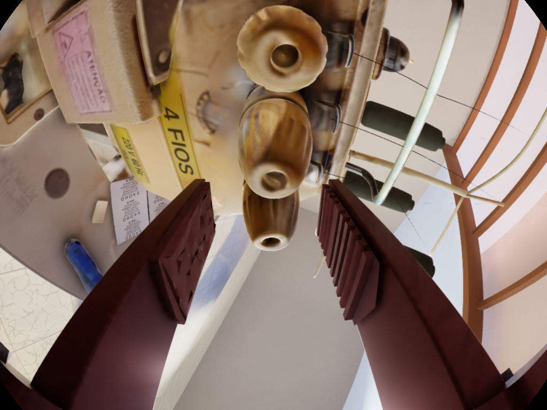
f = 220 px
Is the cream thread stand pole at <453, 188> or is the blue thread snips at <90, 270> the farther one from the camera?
the cream thread stand pole
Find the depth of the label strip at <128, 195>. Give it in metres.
0.21 m
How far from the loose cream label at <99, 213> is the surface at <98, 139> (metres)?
0.47 m
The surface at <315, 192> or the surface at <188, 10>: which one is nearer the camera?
the surface at <188, 10>
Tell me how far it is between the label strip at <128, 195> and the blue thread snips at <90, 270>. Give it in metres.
0.09 m
